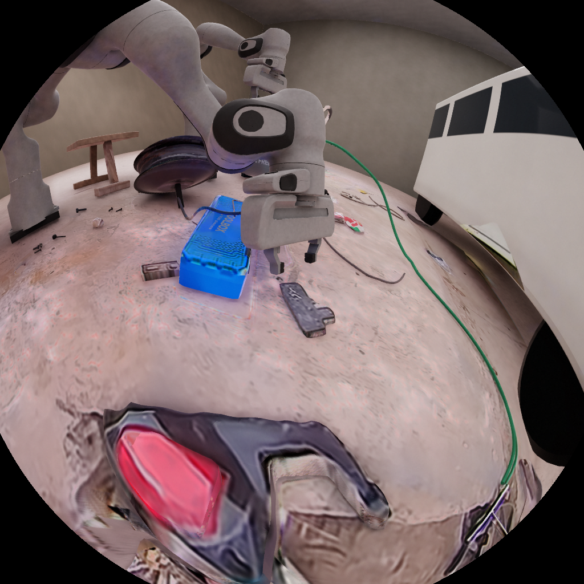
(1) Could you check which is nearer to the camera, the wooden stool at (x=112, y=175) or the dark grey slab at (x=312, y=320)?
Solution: the dark grey slab
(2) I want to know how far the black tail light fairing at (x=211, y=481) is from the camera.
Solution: about 13.9 centimeters
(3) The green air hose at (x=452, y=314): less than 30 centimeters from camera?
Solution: no
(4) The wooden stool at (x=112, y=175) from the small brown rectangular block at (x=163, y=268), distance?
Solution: about 60.9 centimeters
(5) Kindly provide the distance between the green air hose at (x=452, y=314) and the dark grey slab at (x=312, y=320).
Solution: about 57.0 centimeters
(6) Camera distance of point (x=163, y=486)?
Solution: about 12.3 centimeters
